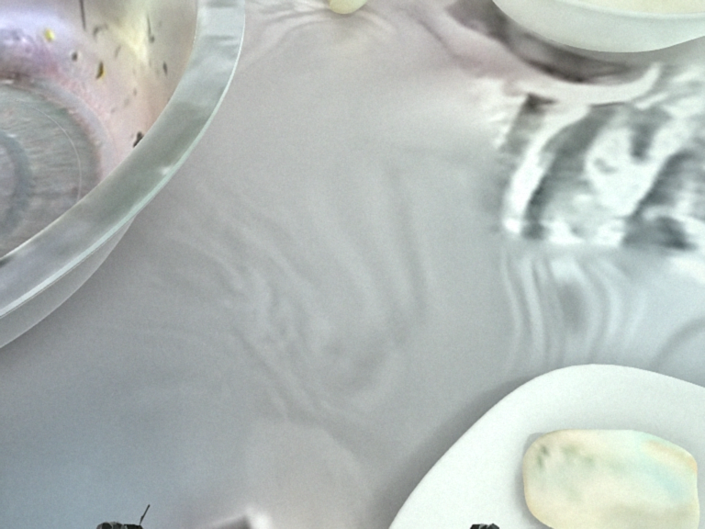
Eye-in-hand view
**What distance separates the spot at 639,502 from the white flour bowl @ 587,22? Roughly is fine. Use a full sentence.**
The spot at 639,502 and the white flour bowl @ 587,22 sit about 22 cm from each other.

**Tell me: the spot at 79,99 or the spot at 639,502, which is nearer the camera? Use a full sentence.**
The nearer to the camera, of the spot at 79,99 and the spot at 639,502, is the spot at 639,502.

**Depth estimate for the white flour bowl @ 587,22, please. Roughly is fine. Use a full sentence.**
The estimated depth of the white flour bowl @ 587,22 from the camera is 31 cm.

